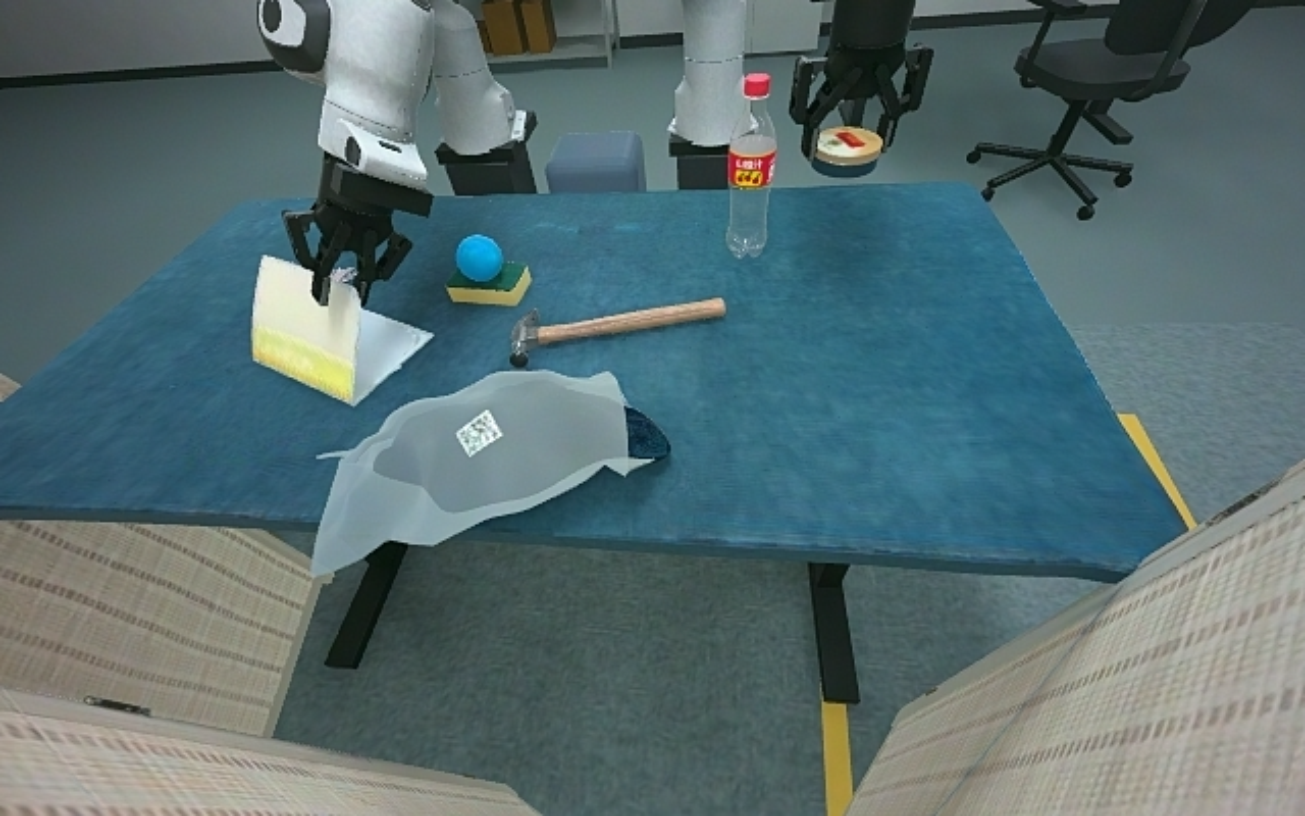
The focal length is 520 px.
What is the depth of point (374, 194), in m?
0.531
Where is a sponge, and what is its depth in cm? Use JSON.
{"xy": [465, 286], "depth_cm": 76.9}
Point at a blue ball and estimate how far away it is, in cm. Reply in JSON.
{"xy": [486, 253], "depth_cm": 73.5}
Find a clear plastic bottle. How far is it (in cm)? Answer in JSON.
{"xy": [743, 182], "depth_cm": 71.2}
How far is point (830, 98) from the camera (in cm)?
55.6
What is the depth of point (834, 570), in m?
1.123
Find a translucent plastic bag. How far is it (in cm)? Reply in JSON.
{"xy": [508, 417], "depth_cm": 53.7}
